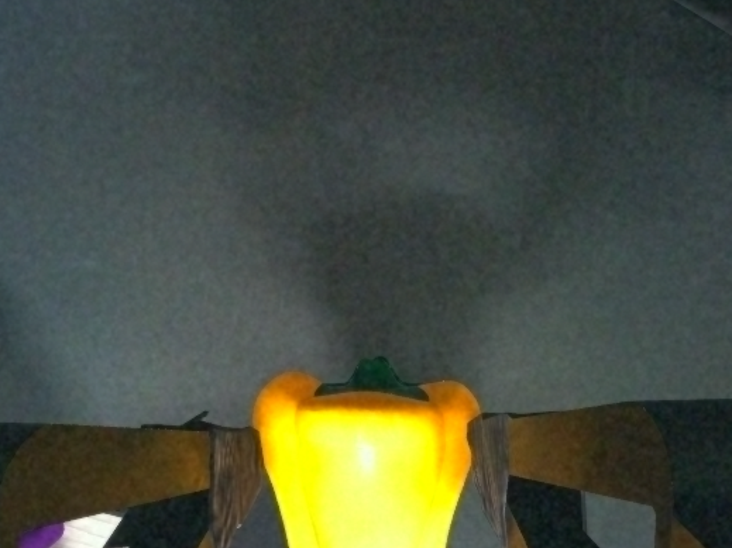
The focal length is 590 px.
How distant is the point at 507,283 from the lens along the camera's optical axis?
17.4cm

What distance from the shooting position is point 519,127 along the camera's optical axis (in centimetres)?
17.0

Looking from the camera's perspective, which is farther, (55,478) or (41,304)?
(41,304)

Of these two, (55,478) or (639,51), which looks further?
(639,51)

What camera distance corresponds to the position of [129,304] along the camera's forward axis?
0.572ft

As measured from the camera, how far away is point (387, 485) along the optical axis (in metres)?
0.110

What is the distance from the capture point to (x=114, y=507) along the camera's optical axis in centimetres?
7.2

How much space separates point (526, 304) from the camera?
0.572 feet

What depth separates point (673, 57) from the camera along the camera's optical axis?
0.553 ft

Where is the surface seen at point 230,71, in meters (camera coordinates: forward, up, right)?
(0.169, 0.057, -0.038)

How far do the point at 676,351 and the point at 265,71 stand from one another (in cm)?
14.6

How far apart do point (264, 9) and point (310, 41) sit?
15 millimetres

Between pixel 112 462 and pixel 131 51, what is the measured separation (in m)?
0.133

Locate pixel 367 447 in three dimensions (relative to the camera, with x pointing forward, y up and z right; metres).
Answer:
(0.108, -0.032, 0.000)

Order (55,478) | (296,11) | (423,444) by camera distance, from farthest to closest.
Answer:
(296,11) → (423,444) → (55,478)

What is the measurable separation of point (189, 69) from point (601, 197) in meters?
0.123

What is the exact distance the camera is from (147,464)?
0.263ft

